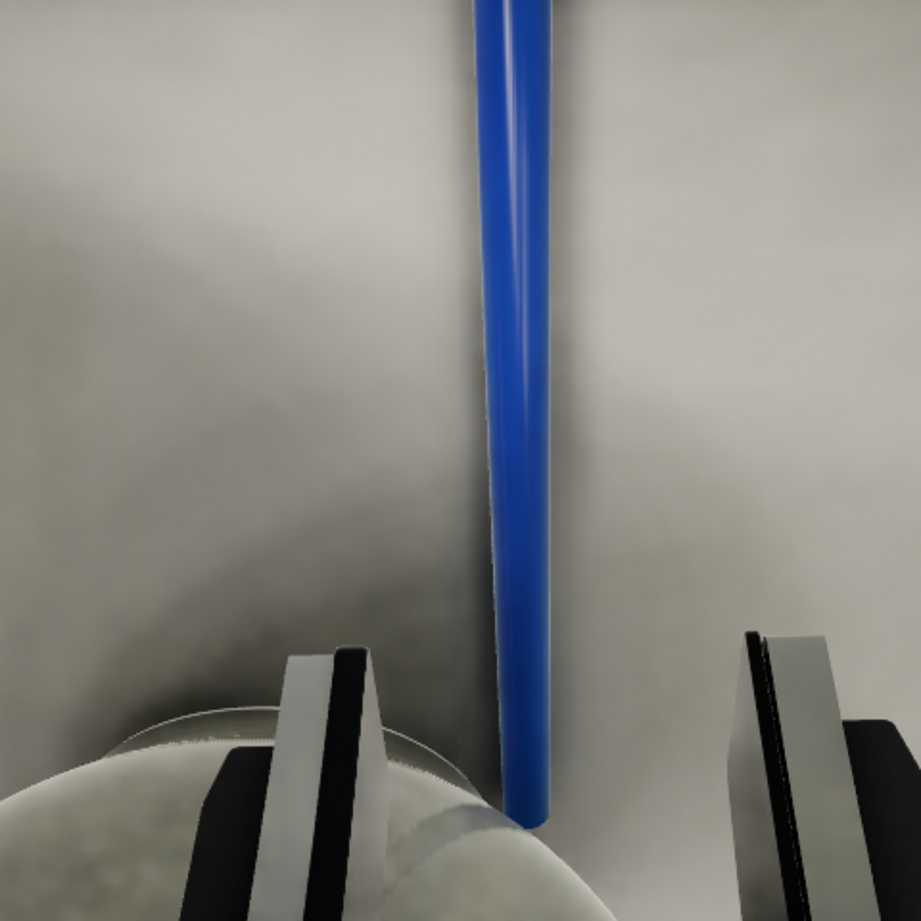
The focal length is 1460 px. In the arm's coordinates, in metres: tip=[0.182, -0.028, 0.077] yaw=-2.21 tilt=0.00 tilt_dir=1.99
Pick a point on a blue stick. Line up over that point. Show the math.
Blue stick: pixel (526, 417)
Where the gripper would land: (563, 268)
Gap right in the image ≈ -0.005 m
Gap up in the image ≈ -0.017 m
Image right, in the arm's axes = (cos(yaw), sin(yaw)) = (cos(-2.21), sin(-2.21)) = (-0.597, -0.803)
Image up, in the arm's axes = (-sin(yaw), cos(yaw)) = (0.803, -0.597)
Move = gap right × image right + gap up × image up = -0.005 × (-0.597, -0.803) + (-0.017) × (0.803, -0.597) = (-0.011, 0.014) m
Target = tip + move = (0.182, -0.028) + (-0.011, 0.014) = (0.171, -0.014) m
Distance to move = √((-0.011)² + 0.014²) = 0.018 m
Lined up before the move (within 0.02 m)? 0.018 < 0.02, so yes
